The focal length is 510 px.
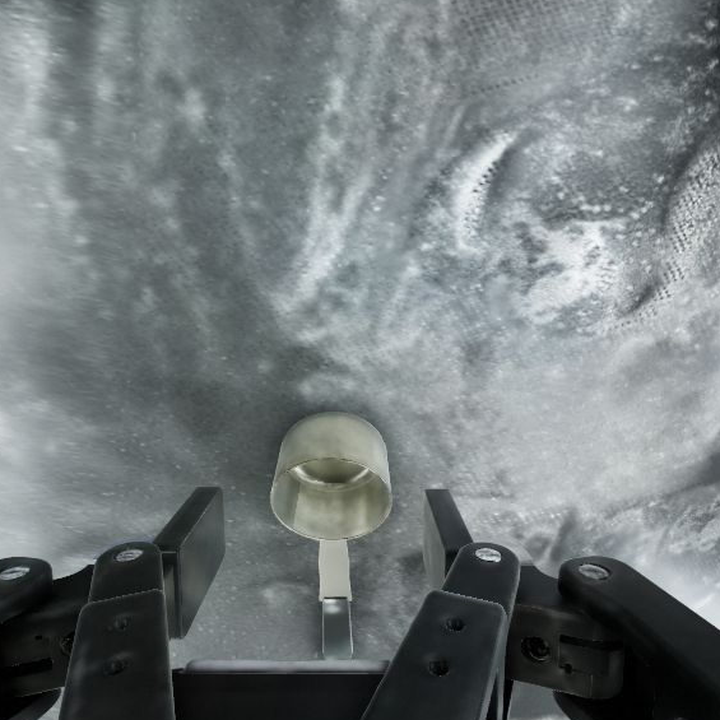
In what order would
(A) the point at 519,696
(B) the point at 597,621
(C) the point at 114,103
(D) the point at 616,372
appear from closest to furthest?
(B) the point at 597,621 < (C) the point at 114,103 < (D) the point at 616,372 < (A) the point at 519,696

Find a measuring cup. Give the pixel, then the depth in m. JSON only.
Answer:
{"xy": [338, 472], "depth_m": 0.200}

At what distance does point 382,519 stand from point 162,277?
115mm

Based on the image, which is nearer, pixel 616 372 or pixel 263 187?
pixel 263 187

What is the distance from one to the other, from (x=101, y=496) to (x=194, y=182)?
0.131m

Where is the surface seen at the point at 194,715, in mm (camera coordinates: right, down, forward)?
(-21, 45, 63)

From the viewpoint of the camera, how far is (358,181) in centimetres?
17.0

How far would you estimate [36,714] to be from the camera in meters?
0.090

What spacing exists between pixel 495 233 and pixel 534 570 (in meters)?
0.113

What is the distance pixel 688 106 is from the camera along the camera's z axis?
0.537ft

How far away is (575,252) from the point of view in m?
0.178

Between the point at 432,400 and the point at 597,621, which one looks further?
the point at 432,400

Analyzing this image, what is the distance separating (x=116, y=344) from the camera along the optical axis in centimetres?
18.6

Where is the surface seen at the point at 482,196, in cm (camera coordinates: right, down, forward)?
(4.1, -5.5, 17.2)

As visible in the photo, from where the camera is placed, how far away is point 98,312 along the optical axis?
0.183 m

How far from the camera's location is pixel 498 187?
0.171 metres

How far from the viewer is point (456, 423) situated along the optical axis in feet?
0.649

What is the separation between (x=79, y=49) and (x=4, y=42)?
2.3 centimetres
